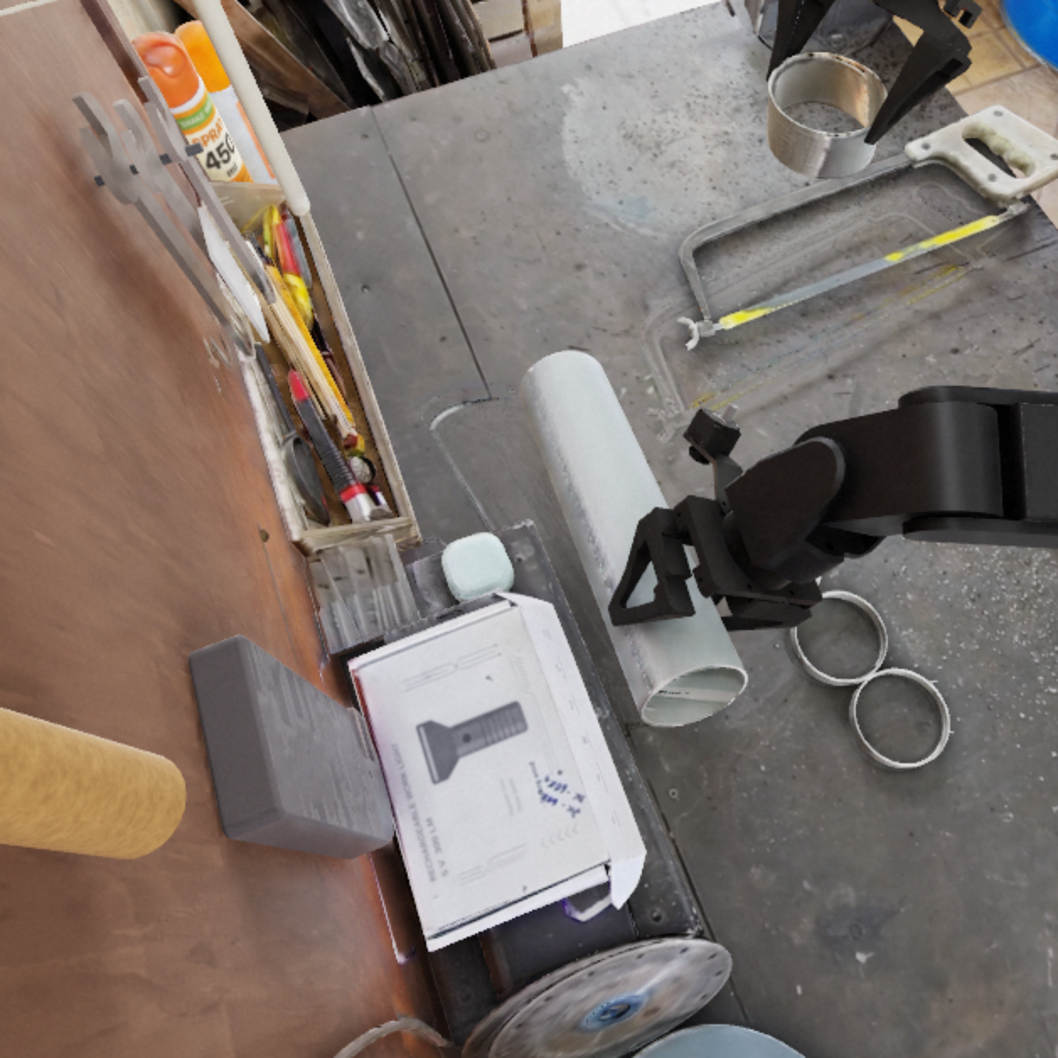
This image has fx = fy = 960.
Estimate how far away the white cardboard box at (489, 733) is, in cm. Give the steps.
Actual span ~ 18.0 cm
Edge pixels: (457, 618), (539, 908)
Span in pixels = sqrt((539 - 457)**2 + (908 - 618)**2) = 301 px
Distance from the camera = focal length * actual span / span in pixels = 960 * 18.0 / 301 = 57.4 cm
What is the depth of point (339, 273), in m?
0.974
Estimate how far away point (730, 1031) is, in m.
0.652
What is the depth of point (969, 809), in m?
0.734
